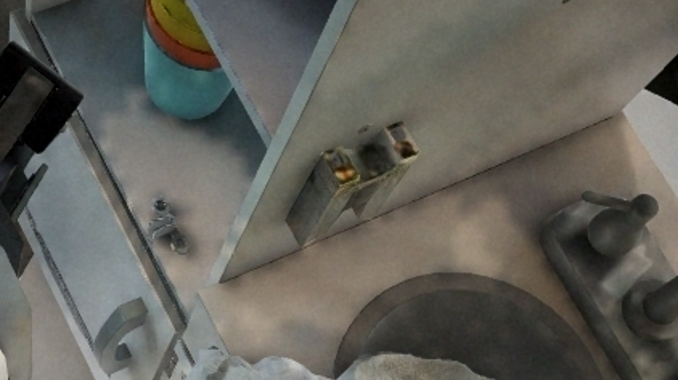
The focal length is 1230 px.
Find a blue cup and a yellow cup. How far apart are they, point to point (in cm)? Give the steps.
Blue cup: pixel (193, 88), depth: about 76.5 cm
Yellow cup: pixel (183, 29), depth: about 70.4 cm
Gap in the image plane: about 2.4 cm
Depth gap = 76.5 - 70.4 = 6.1 cm
Distance = sqrt(gap in the image plane^2 + depth gap^2) = sqrt(2.4^2 + 6.1^2) = 6.6 cm
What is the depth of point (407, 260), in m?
0.713
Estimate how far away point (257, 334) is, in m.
0.685
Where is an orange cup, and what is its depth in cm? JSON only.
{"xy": [193, 53], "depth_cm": 72.2}
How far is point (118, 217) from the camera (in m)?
0.798
